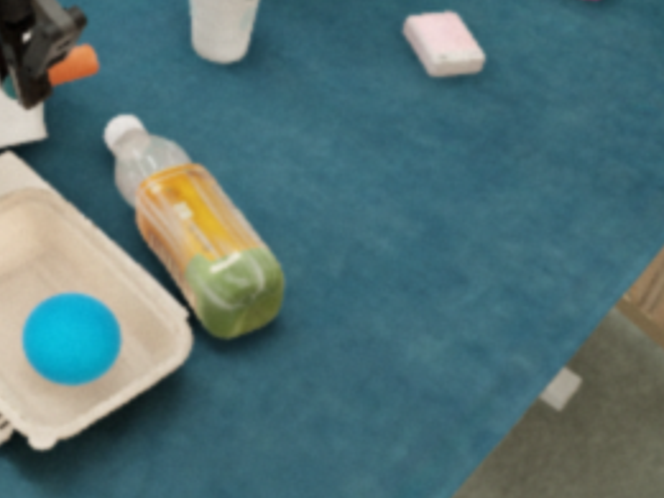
**how much behind the clear bottle at (x=238, y=300) is the spot at (x=231, y=192)**
approx. 0.140m

**Depth comparison between the spot at (x=593, y=220) and the blue ball at (x=88, y=343): which is farther?**
the spot at (x=593, y=220)

**Let me check the distance from the clear bottle at (x=238, y=300) to the blue ball at (x=88, y=343).**
approx. 0.104m

**the camera and the spot at (x=320, y=157) less than 1m apart? Yes or no?**
yes

**what depth is the spot at (x=358, y=392) at**
approx. 0.712m

